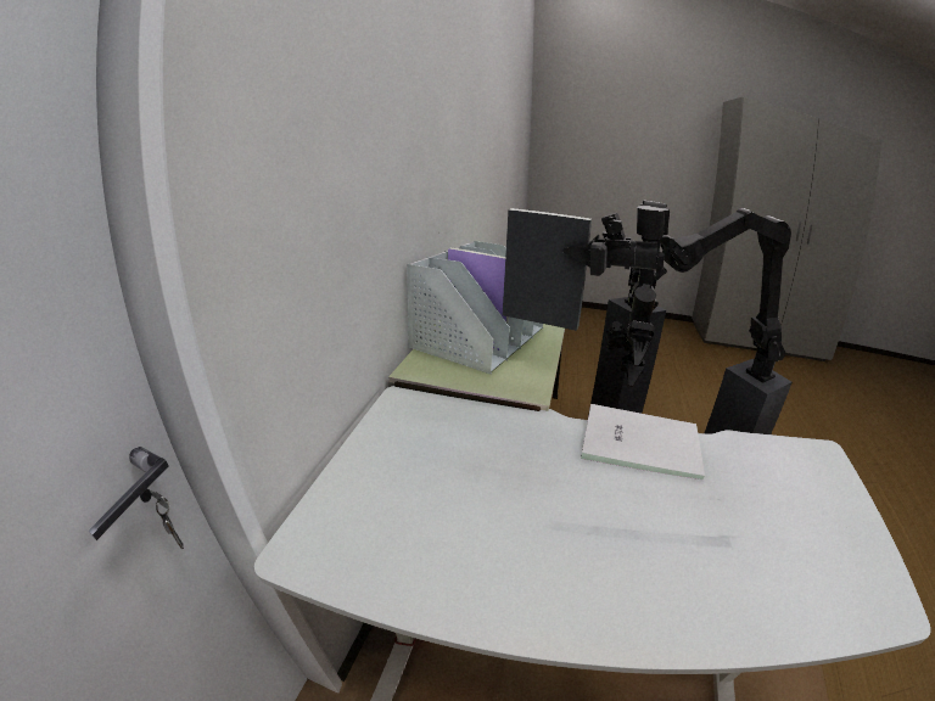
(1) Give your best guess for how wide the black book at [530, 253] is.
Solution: The black book at [530, 253] measures 0.185 m across.
